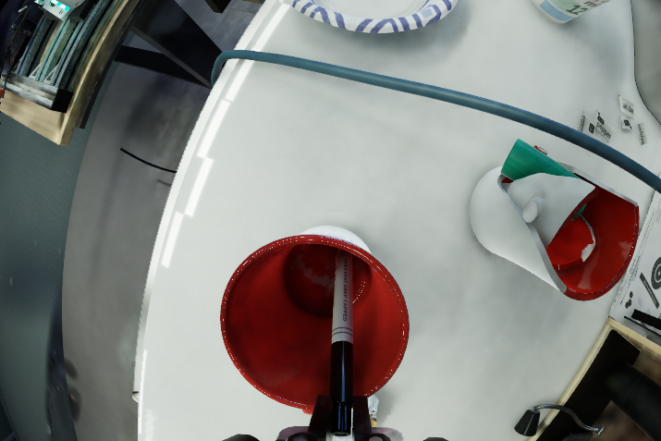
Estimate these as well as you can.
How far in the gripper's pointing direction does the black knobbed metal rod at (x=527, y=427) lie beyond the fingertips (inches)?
5.1 in
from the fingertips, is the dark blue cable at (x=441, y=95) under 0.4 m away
yes
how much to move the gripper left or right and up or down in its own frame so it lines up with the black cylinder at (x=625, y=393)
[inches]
right: 12.7 in, then down: 3.1 in
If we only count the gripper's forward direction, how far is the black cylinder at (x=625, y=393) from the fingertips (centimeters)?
8.2 cm
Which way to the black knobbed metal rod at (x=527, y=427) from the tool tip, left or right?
right
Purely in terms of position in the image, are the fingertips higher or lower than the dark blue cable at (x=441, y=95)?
lower
